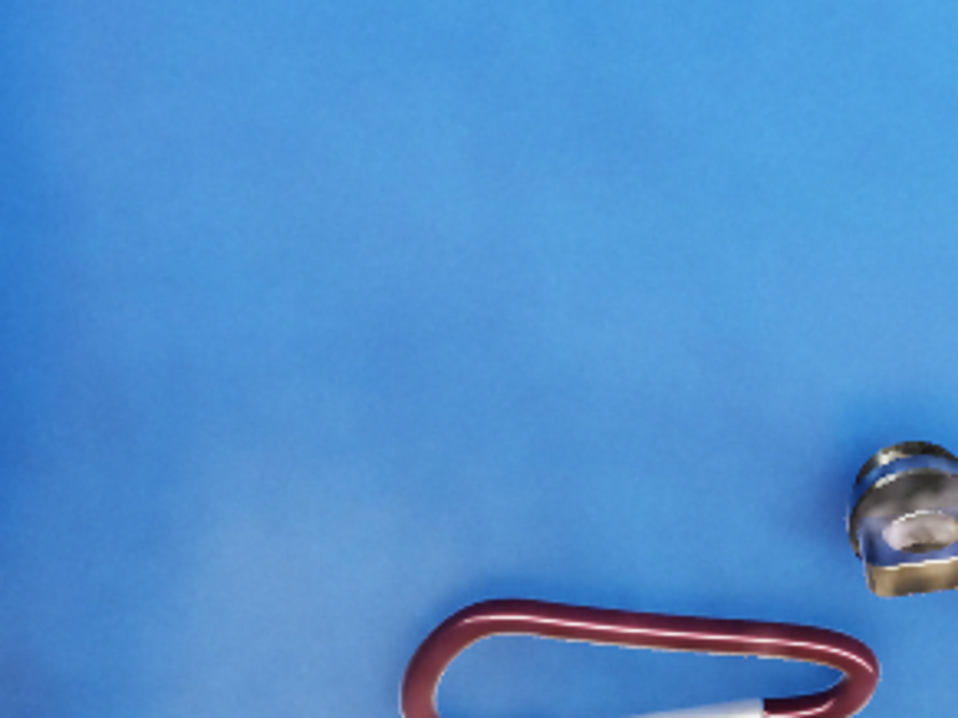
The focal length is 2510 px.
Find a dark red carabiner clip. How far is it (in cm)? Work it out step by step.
Position in the image: (735, 634)
Endpoints: (399, 685), (874, 685)
Span in pixels = 874 − 399 = 475 px
Physical span ≈ 4.5 cm
Depth = focal length × physical span ÷ span in pixels = 2510 × 4.5 ÷ 475 = 23.8 cm
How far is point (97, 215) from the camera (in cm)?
21.1
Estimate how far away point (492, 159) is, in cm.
20.8
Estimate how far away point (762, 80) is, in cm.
20.4
